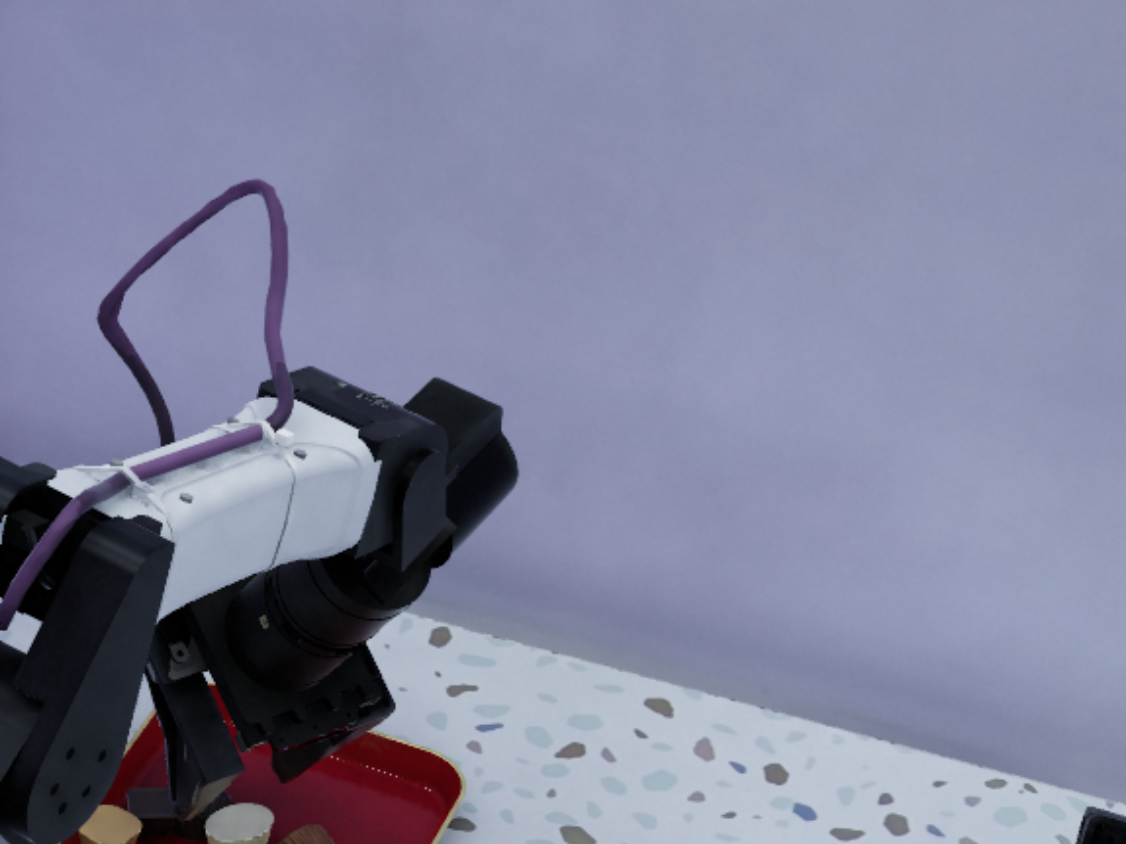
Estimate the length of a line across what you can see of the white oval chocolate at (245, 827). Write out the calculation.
Physical span: about 3.3 cm
Opposite edges: (207, 835), (271, 822)
Span in pixels = sqrt((271 - 207)^2 + (835 - 822)^2) = 65 px
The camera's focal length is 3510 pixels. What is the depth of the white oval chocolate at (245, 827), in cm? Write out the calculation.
Depth = focal length * physical span / span in pixels = 3510 * 3.3 / 65 = 178.2 cm
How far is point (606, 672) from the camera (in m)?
1.93
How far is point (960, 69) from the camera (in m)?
1.74
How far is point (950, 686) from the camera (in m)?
1.93
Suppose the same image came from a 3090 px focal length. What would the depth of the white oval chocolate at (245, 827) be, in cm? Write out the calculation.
Depth = focal length * physical span / span in pixels = 3090 * 3.3 / 65 = 156.9 cm
